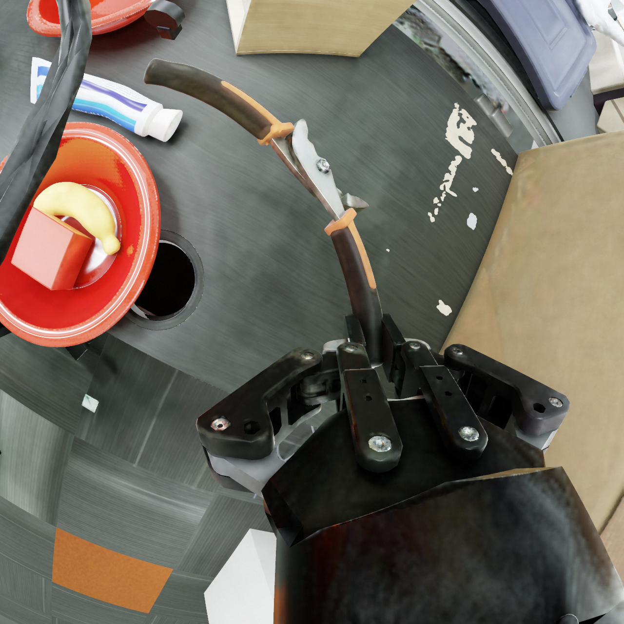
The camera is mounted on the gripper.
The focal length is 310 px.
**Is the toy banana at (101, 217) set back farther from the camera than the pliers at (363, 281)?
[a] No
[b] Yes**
b

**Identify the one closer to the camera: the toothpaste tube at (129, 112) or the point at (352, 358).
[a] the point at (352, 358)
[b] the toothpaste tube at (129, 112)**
a

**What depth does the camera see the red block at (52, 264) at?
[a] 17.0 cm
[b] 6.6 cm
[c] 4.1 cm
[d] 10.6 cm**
a

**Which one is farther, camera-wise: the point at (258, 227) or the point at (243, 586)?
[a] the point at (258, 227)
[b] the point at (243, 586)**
b

